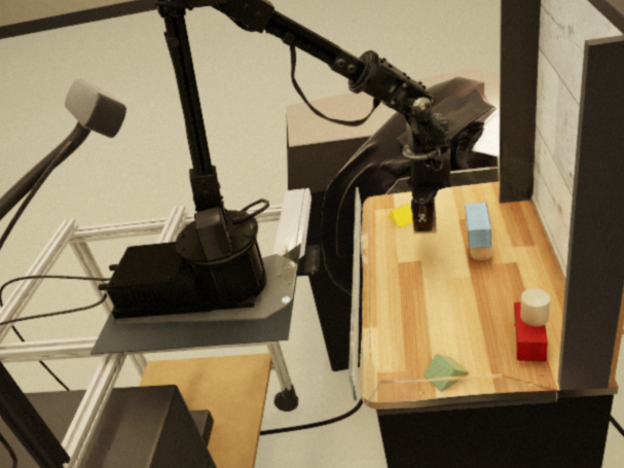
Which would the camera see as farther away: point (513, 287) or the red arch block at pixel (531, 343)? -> Point (513, 287), by depth.
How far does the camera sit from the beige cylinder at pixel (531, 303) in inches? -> The camera is 24.1 inches from the beige cylinder at pixel (531, 303).
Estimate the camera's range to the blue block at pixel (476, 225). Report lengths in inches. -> It's about 29.0 inches away.
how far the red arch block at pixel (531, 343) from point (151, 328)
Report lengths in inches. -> Looks like 17.7 inches.
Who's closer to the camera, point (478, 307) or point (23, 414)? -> That's point (23, 414).
